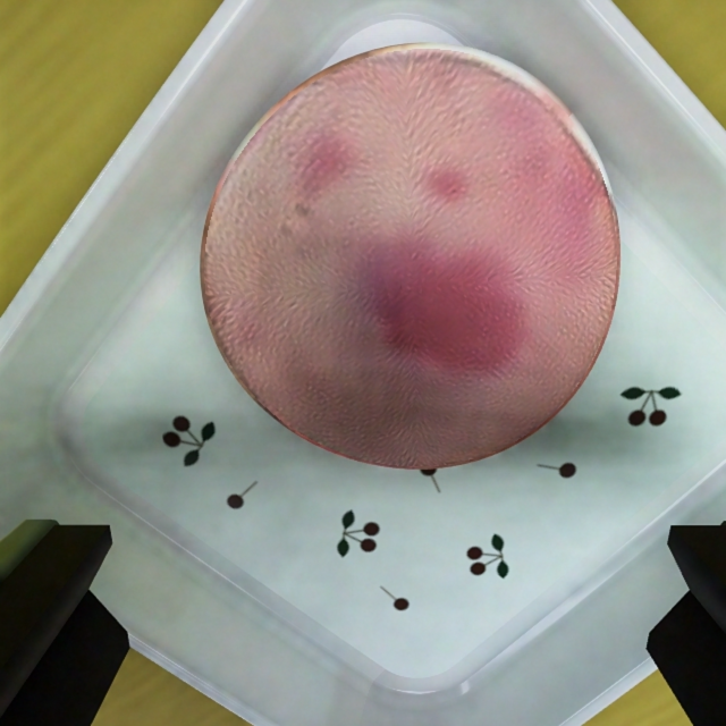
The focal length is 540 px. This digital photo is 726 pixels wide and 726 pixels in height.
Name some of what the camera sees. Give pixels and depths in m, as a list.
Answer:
- pink ham slice [480, 276]: 0.110 m

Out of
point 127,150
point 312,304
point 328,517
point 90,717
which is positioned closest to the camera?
point 90,717

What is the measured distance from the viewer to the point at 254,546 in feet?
0.44

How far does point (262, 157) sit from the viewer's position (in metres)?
0.10

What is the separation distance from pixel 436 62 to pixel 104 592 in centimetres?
12.8

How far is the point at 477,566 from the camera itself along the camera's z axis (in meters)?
0.14

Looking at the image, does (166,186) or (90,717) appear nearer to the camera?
(90,717)

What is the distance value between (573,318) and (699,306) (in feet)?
0.10

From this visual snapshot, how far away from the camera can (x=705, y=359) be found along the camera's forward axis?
120 mm

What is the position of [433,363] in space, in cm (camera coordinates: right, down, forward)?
(1.5, 0.0, 11.6)

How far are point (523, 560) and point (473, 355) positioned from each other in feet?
0.19

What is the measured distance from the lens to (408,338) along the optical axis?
4.50 inches

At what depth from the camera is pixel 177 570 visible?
0.13 meters

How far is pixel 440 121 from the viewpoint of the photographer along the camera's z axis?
0.329 ft

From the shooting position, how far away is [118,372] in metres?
0.12

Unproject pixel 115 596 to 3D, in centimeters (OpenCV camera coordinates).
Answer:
(-5.5, 5.2, 12.1)

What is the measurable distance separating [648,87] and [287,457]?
3.96 inches

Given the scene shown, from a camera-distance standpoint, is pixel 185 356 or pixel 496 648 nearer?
pixel 185 356
